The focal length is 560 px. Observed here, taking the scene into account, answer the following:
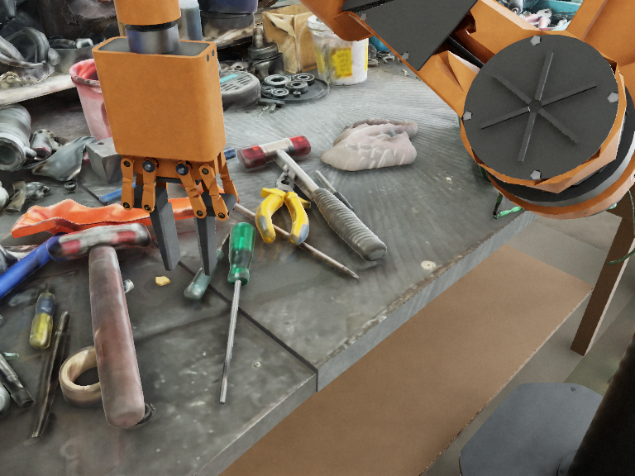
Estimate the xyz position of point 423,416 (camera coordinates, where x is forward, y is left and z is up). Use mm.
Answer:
(1355, -259, -437)

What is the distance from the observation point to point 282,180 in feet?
2.304

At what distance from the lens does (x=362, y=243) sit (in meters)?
0.571

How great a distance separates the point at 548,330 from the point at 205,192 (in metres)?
1.391

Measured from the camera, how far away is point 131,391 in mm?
402

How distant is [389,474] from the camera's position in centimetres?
123.0

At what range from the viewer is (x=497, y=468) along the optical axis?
1131mm

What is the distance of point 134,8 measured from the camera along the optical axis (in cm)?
36.7

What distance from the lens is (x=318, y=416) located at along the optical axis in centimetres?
135.3

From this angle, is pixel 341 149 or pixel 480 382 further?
pixel 480 382

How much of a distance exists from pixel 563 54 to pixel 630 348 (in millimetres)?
832

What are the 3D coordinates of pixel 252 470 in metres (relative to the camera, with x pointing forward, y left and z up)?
(1.234, 0.144, -0.518)

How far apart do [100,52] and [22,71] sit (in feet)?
1.614

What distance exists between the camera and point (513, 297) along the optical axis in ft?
5.621

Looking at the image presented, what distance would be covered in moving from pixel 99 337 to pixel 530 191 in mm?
358

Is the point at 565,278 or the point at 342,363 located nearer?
the point at 342,363
